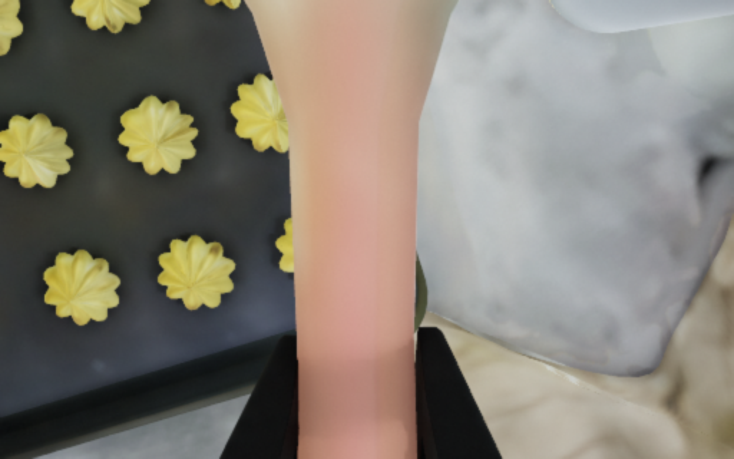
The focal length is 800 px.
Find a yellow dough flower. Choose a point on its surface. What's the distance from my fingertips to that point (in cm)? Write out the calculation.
Where the fingertips would meet: pixel (359, 355), depth ≈ 12.2 cm
Yellow dough flower: pixel (199, 266), depth ≈ 35.5 cm
Ahead = object depth − fingertip depth = 35.5 − 12.2 = 23.3 cm
Right of the fingertips ≈ -7.3 cm
Down from the fingertips ≈ -0.3 cm
Total distance = √(ahead² + right² + down²) = √(23.3² + (-7.3)² + (-0.3)²) = 24.4 cm
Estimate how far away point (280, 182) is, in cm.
36.5
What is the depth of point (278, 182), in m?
0.365
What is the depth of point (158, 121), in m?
0.344
